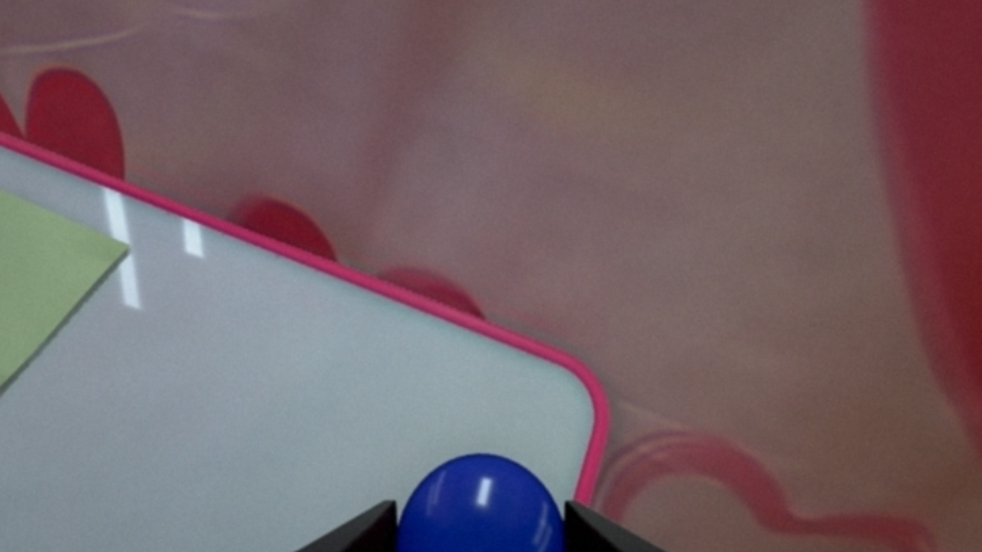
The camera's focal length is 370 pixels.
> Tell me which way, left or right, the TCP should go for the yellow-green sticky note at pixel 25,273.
Left, judging by the image.
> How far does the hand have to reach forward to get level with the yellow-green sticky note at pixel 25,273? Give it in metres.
That'd be 0.090 metres.
